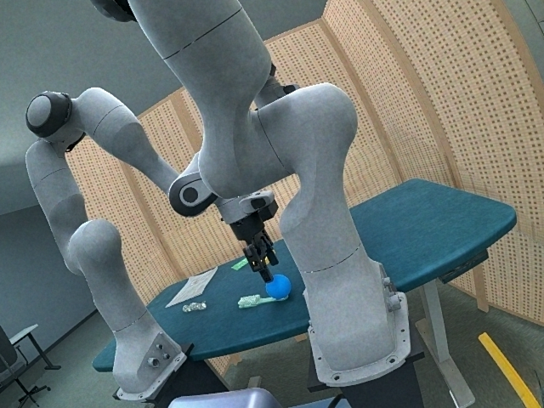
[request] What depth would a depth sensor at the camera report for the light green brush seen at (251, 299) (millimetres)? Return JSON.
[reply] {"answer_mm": 685}
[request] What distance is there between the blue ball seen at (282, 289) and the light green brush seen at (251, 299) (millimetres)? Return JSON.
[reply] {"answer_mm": 121}
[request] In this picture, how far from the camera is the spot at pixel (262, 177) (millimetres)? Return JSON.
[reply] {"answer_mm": 365}
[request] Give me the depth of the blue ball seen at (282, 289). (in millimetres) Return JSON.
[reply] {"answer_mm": 615}
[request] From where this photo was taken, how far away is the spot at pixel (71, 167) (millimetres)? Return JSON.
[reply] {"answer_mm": 1051}
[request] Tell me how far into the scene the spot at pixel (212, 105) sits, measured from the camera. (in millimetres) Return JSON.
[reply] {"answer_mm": 283}
